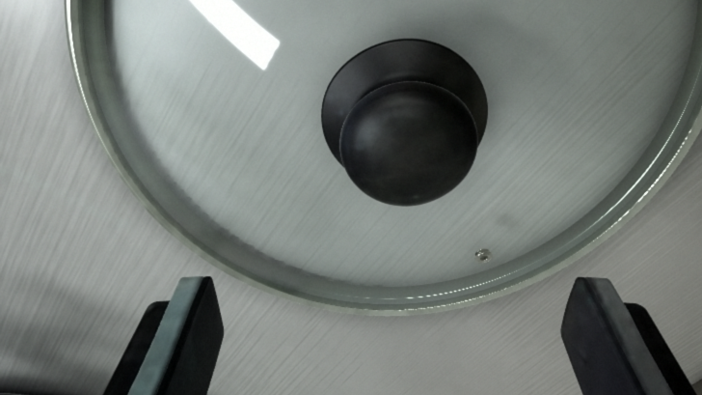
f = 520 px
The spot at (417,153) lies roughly 41 mm from the fingertips.
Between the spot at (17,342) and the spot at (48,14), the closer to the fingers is the spot at (48,14).
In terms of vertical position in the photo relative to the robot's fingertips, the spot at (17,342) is further down.
